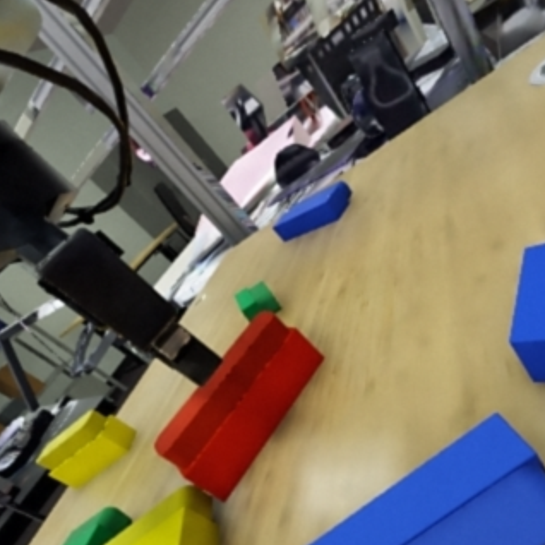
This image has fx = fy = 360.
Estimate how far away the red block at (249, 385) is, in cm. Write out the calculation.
Real span ~ 12.4 cm
Endpoints: (185, 478), (290, 327)
Span in the image = sqrt((290 - 185)**2 + (478 - 327)**2) = 184 px
Distance from the camera = focal length * real span / span in the image = 360 * 12.4 / 184 = 24.3 cm
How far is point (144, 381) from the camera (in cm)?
56.8
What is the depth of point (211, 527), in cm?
23.3
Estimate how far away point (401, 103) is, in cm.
67.0
